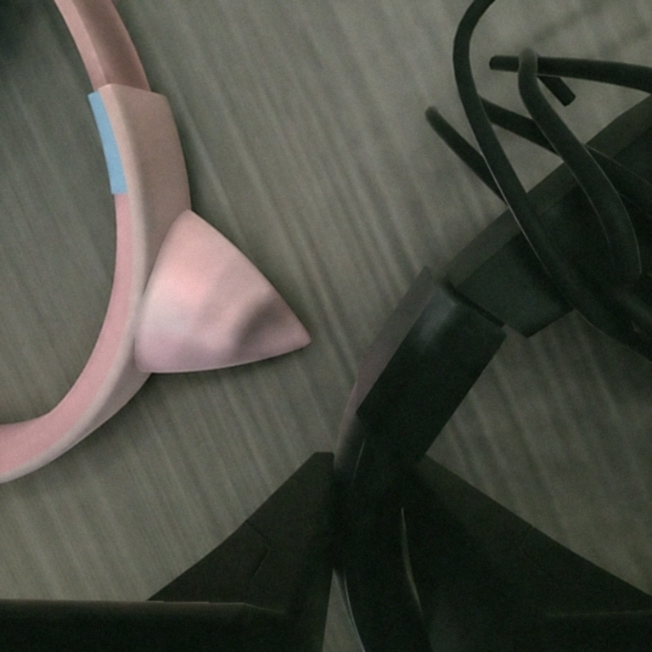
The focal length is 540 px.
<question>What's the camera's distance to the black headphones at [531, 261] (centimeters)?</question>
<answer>around 7.7 cm</answer>
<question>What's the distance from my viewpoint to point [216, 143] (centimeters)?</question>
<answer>around 15.7 cm</answer>
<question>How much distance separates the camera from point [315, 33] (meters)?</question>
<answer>around 0.144 m</answer>
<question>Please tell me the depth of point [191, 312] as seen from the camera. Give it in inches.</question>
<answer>around 5.5 in</answer>
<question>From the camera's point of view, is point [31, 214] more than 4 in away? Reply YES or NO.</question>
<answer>YES</answer>
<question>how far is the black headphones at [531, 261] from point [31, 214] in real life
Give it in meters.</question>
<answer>around 0.166 m</answer>
